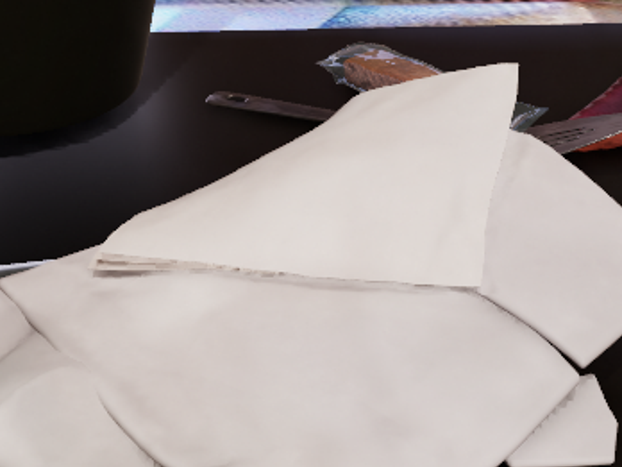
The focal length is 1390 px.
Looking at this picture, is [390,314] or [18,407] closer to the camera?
[18,407]

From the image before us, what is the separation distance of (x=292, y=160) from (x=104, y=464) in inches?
7.83

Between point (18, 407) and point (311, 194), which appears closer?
point (18, 407)

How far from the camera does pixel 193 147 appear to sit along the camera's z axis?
2.519 ft

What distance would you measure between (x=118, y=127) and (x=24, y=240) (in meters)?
0.132

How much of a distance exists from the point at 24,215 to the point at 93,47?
0.100 meters

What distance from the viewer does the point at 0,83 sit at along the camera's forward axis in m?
0.717

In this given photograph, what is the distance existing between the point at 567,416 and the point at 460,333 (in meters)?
0.052

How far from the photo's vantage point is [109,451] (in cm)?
50.1

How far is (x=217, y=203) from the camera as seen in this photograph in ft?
2.045

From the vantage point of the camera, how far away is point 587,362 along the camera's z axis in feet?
1.769

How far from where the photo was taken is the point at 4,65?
2.333 feet

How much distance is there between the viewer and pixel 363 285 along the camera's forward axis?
579 mm

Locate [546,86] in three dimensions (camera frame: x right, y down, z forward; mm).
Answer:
(142, -89, 842)

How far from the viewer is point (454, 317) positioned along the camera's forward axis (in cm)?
55.7

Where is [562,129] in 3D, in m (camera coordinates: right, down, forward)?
(0.135, -0.056, 0.751)

